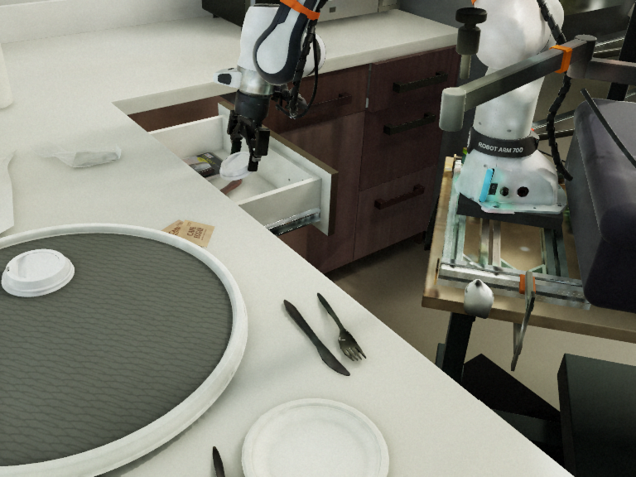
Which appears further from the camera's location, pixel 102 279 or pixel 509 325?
pixel 509 325

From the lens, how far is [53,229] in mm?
953

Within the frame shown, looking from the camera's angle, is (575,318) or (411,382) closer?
(411,382)

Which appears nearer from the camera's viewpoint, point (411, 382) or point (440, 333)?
point (411, 382)

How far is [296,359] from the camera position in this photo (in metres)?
0.791

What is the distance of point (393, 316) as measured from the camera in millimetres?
2215

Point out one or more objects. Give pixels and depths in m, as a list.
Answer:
- drawer (388,218): 2.335 m
- black plastic knife (327,356): 0.794 m

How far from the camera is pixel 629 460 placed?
4.913 ft

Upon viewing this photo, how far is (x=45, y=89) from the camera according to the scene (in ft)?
4.975

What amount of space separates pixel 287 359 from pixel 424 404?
0.174 metres

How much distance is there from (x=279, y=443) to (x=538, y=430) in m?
1.206

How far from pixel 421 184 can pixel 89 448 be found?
6.147ft

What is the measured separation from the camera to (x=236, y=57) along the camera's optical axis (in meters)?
1.773

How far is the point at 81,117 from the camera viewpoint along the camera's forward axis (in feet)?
4.550

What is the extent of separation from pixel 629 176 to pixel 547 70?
389 millimetres

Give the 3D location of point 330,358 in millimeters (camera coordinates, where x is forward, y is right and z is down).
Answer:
(792, 15, 149)

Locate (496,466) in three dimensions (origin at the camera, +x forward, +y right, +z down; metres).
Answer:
(0.671, 0.188, 0.240)

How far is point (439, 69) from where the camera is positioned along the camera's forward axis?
2.090 metres
